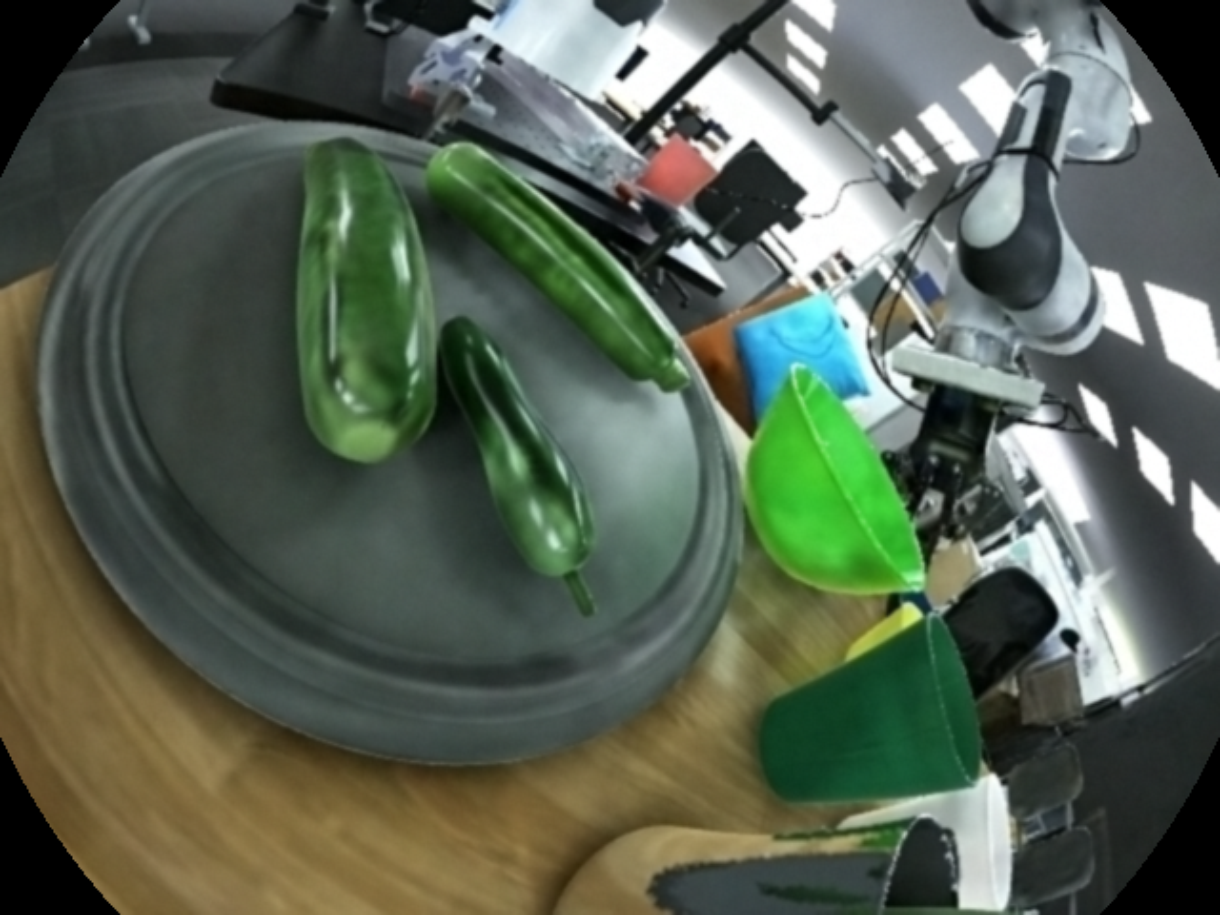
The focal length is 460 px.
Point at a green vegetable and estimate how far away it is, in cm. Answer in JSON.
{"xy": [548, 490], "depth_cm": 12.9}
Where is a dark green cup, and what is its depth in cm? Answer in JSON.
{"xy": [811, 738], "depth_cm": 14.3}
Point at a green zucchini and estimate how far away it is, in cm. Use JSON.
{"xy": [582, 279], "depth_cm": 21.7}
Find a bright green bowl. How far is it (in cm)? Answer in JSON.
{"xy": [864, 540], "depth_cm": 18.9}
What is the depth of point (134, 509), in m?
0.06
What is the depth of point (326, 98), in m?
0.20
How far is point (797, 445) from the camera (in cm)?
21.3
